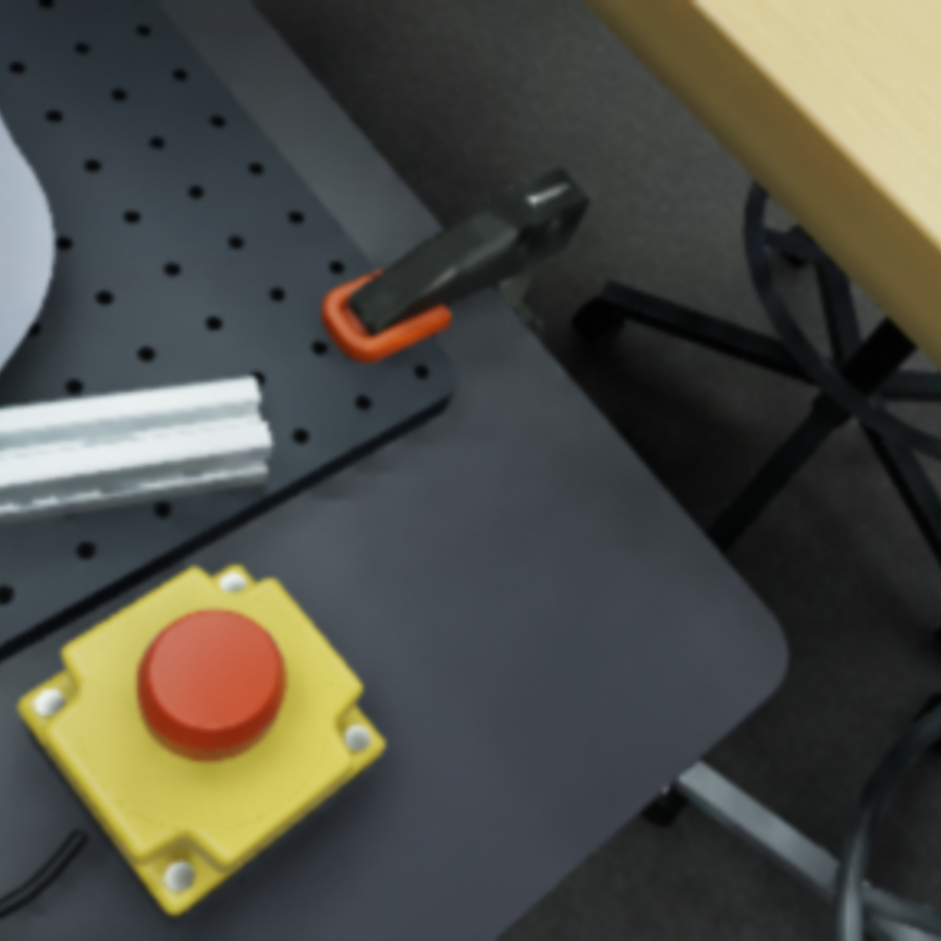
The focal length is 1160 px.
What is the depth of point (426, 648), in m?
0.37
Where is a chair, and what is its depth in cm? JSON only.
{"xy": [870, 383], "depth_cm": 139.5}
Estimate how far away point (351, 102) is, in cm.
165.0
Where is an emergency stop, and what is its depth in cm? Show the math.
Position in the image: (240, 687)
Edge pixels: (85, 814), (323, 635)
Apparent span = sqrt((323 - 85)^2 + (814 - 635)^2) = 298 px
True span: about 7.1 cm
Depth = focal length * true span / apparent span = 1160 * 7.1 / 298 = 27.6 cm
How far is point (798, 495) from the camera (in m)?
1.52
